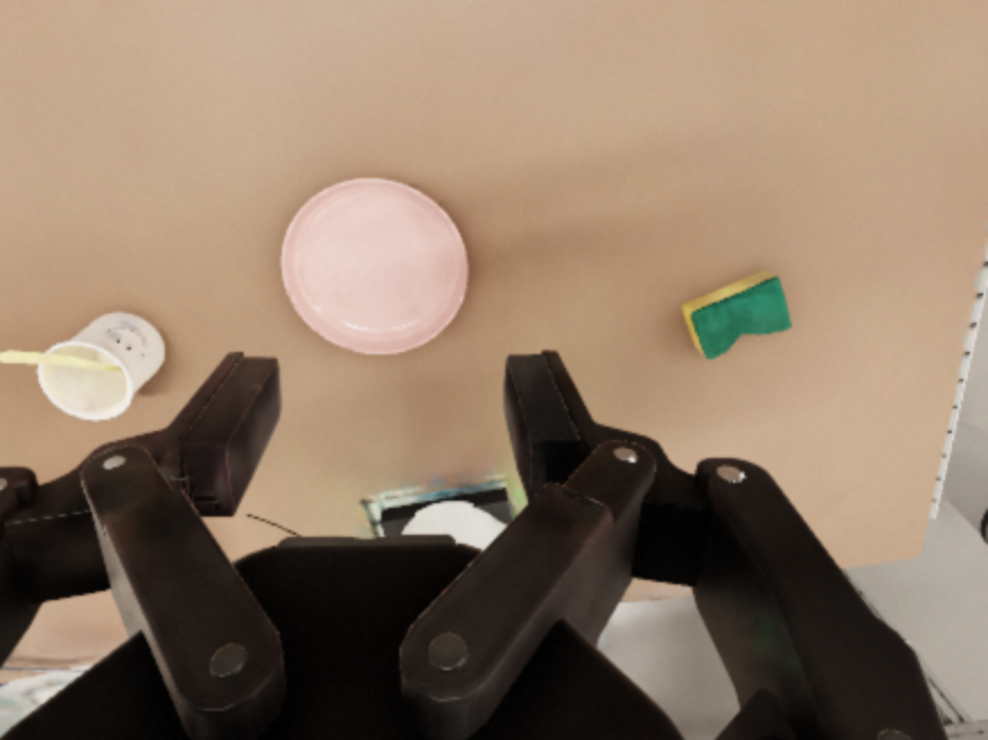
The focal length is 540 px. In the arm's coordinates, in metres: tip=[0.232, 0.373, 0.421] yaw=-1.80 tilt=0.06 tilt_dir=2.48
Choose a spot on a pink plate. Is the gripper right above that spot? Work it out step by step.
Pink plate: at (348, 238)
Where the gripper would land: (429, 160)
Offset right in the image ≈ -0.087 m
Offset up in the image ≈ -0.083 m
Image right, in the arm's axes = (cos(yaw), sin(yaw)) = (cos(-1.80), sin(-1.80)) = (-0.227, -0.974)
Image up, in the arm's axes = (-sin(yaw), cos(yaw)) = (0.974, -0.227)
Move = offset right * image right + offset up * image up = -0.087 * (-0.227, -0.974) + (-0.083) * (0.974, -0.227) = (-0.061, 0.104) m
New position = tip + move = (0.232, 0.373) + (-0.061, 0.104) = (0.171, 0.477) m
Distance to move = sqrt((-0.061)^2 + 0.104^2) = 0.121 m
Lined up (within 0.02 m)? 0.121 >= 0.02, so no
